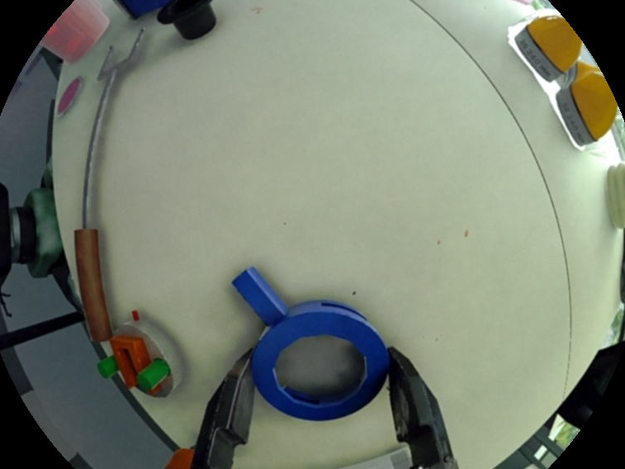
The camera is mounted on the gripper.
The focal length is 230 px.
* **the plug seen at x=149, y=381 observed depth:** 8 centimeters.
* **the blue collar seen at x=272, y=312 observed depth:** 11 centimeters.
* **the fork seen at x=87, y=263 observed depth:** 10 centimeters.
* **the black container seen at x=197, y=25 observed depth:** 11 centimeters.
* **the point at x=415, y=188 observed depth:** 12 centimeters.
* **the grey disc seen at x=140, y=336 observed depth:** 10 centimeters.
